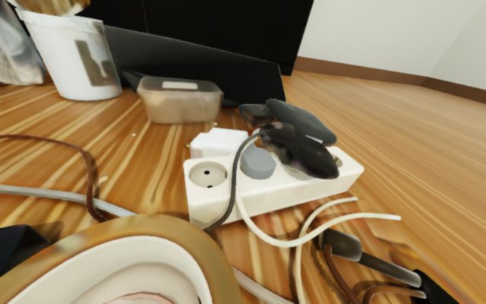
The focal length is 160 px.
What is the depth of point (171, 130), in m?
0.255
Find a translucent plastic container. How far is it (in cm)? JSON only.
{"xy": [165, 96], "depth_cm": 24.3}
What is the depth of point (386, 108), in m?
0.585
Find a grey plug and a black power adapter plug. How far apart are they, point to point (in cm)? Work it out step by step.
Grey plug: pixel (254, 162), depth ≈ 14.3 cm
Black power adapter plug: pixel (287, 146), depth ≈ 15.3 cm
Difference across the image ≈ 3.6 cm
Depth difference = 15.3 − 14.3 = 1.0 cm
Distance = √(difference across the image² + depth difference²) = √(3.6² + 1.0²) = 3.7 cm
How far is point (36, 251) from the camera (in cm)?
10.2
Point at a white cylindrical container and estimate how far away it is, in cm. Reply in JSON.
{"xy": [85, 42], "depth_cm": 26.1}
